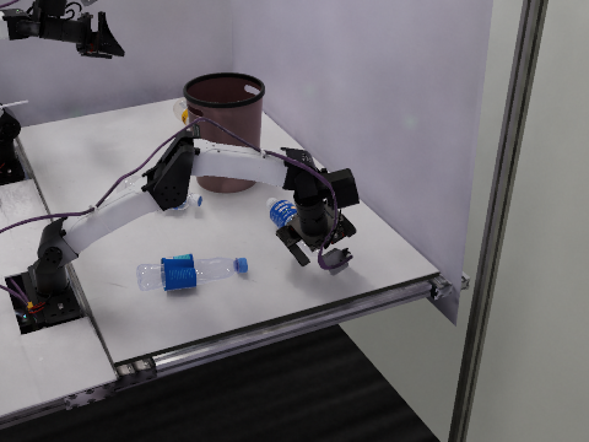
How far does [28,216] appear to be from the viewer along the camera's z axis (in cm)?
182.3

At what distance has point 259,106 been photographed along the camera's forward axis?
1868 mm

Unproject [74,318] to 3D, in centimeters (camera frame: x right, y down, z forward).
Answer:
(-43.3, 19.2, 151.6)

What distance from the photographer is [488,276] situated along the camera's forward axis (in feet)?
5.327

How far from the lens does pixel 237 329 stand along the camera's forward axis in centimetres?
151.0

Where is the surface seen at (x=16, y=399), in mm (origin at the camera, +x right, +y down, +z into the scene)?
(-478, 307, 1322)

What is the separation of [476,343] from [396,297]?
230mm

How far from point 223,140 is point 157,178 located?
17.17 inches

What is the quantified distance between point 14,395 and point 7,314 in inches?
9.18

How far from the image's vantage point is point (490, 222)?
1.576 metres

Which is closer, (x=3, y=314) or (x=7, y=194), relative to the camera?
(x=3, y=314)

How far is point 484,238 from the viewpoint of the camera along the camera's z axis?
1.596 meters

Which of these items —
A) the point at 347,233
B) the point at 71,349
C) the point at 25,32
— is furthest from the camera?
the point at 25,32

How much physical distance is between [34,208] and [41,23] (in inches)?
18.01

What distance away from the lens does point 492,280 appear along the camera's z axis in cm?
163.6

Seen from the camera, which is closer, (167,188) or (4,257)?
(167,188)

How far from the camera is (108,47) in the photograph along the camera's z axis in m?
1.970

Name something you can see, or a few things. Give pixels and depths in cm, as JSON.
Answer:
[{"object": "clear plastic bottle", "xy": [204, 270], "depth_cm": 160.1}]
